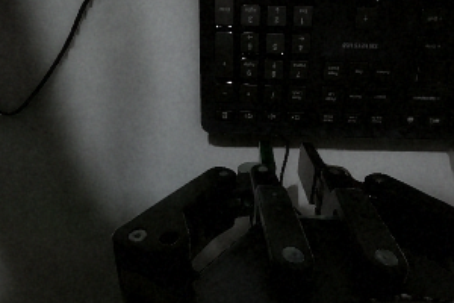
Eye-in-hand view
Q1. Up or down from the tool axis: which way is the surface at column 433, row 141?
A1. Down.

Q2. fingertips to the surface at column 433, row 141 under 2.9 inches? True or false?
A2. False.

